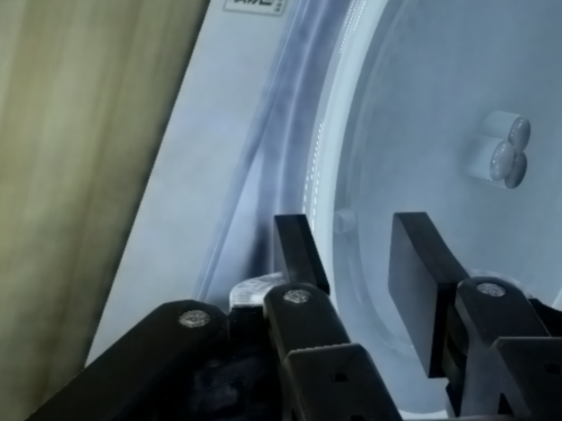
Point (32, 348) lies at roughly 20.0 centimetres from the camera.
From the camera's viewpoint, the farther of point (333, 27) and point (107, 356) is point (333, 27).
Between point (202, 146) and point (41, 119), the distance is 4.4 centimetres.
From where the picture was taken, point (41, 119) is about 18.3 centimetres away.
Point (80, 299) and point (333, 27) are 10.8 centimetres apart.
